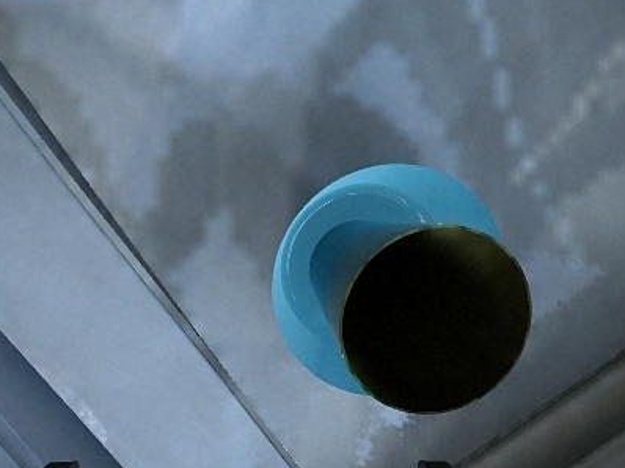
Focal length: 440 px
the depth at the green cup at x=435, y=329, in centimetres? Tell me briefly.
Somewhere near 23.2 centimetres.

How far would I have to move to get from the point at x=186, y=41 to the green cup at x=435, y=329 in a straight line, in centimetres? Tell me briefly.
Somewhere around 20.0 centimetres.

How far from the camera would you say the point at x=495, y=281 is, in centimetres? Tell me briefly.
Its depth is about 20.1 centimetres.

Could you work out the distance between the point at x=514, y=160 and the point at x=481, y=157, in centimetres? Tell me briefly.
They're about 2.1 centimetres apart.

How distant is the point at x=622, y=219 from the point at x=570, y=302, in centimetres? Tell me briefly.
Looks like 6.1 centimetres.

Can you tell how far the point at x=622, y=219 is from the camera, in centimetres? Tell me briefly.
Roughly 31.6 centimetres from the viewpoint.

